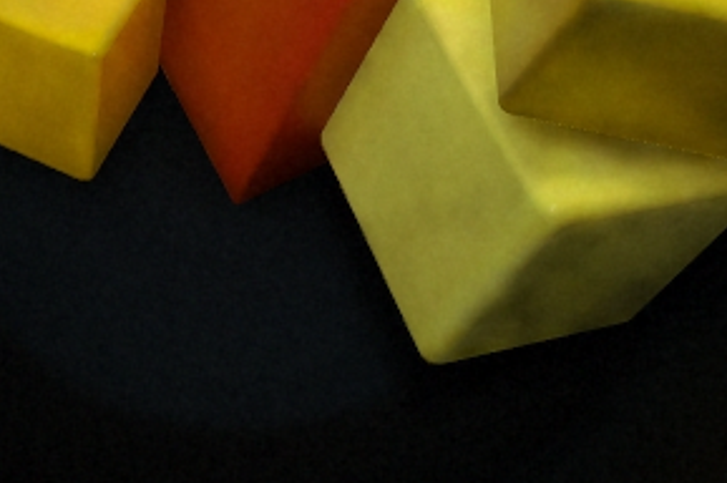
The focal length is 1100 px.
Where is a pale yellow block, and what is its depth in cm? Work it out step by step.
Location: (411, 144)
Opposite edges: (347, 88), (651, 301)
Span in pixels = √((651 - 347)² + (301 - 88)²) = 371 px
Real span ≈ 4.2 cm
Depth = focal length × real span / span in pixels = 1100 × 4.2 / 371 = 12.5 cm
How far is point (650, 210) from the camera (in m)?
0.108
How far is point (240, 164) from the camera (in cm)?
14.5
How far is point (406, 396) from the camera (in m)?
0.133
